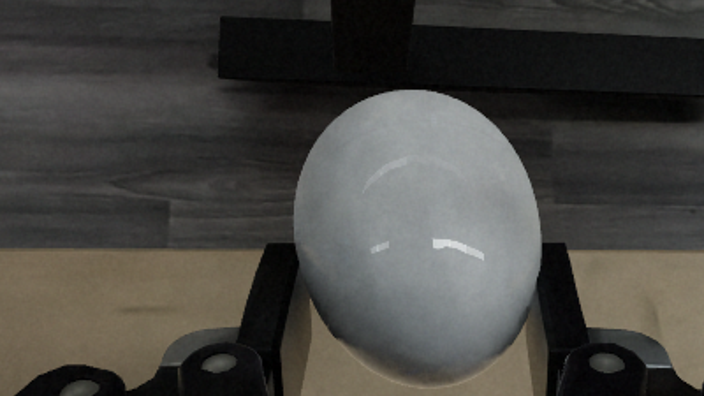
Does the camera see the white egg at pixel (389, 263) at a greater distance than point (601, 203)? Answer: No.
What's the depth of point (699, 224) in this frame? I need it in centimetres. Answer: About 123.6 centimeters.
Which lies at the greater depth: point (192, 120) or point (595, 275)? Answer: Point (192, 120).
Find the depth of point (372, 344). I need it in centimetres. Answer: About 15.3 centimeters.
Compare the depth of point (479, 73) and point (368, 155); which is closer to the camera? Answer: Point (368, 155).
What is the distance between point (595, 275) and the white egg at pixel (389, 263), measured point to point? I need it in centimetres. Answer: About 14.6 centimeters.
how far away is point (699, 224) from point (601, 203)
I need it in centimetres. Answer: About 13.6 centimeters.
